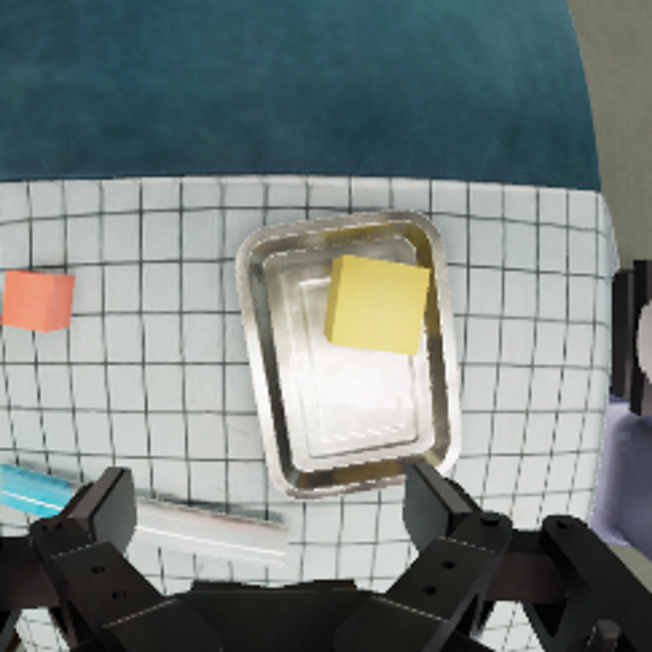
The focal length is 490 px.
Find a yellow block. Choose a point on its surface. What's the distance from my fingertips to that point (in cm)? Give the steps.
Where the fingertips would meet: at (269, 489), depth: about 15.2 cm
Yellow block: at (387, 315), depth: about 36.0 cm
Forward = object depth - fingertip depth = 36.0 - 15.2 = 20.8 cm
Right of the fingertips: about 8.9 cm
Down from the fingertips: about -8.0 cm
Distance = sqrt(forward^2 + right^2 + down^2) = sqrt(20.8^2 + 8.9^2 + (-8.0)^2) = 24.0 cm
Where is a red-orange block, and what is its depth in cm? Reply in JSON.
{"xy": [30, 293], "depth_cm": 38.5}
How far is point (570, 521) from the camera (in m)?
0.09
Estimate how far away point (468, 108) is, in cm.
39.4
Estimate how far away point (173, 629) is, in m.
0.06
